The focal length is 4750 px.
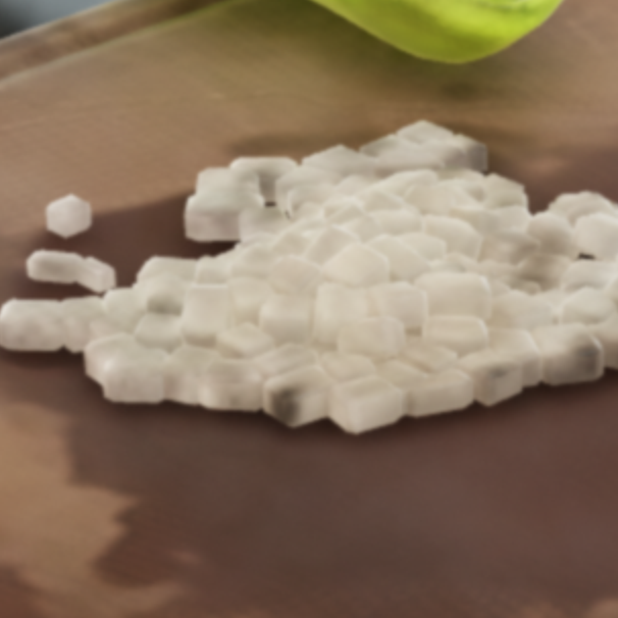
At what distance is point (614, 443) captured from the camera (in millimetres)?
528

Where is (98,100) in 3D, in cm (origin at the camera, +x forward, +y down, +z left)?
(62.4, -2.7, 2.8)

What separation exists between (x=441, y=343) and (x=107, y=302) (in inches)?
1.68

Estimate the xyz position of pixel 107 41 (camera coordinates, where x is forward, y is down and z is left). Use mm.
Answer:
(647, -36, 27)

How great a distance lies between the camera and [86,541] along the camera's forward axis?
511 mm

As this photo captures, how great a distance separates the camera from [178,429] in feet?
1.754

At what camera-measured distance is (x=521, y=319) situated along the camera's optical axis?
544mm

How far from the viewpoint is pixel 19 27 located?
2.288ft

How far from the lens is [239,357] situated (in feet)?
1.773

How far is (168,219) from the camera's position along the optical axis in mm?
588

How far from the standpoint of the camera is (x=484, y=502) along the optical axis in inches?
20.31

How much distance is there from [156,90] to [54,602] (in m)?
0.142

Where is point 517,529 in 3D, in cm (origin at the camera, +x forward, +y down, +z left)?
(51.0, 2.4, -2.2)

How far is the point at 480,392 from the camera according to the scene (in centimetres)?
53.6

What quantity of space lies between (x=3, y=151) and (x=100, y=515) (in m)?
0.104
